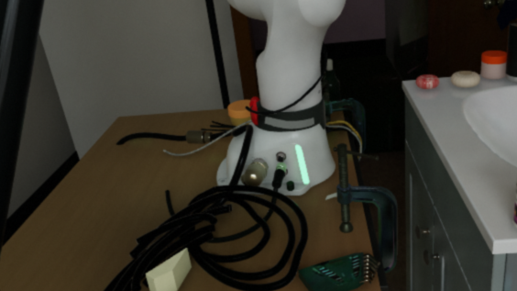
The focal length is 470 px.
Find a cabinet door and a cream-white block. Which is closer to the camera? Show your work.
Cabinet door: at (419, 230), depth ≈ 97.0 cm
Cream-white block: at (171, 276), depth ≈ 60.6 cm
Compare the depths: 60.6 < 97.0
Answer: cream-white block
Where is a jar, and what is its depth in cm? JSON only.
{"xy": [488, 69], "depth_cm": 106.7}
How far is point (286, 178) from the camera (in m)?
0.821
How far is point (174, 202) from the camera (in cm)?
81.6
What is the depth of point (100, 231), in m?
0.756
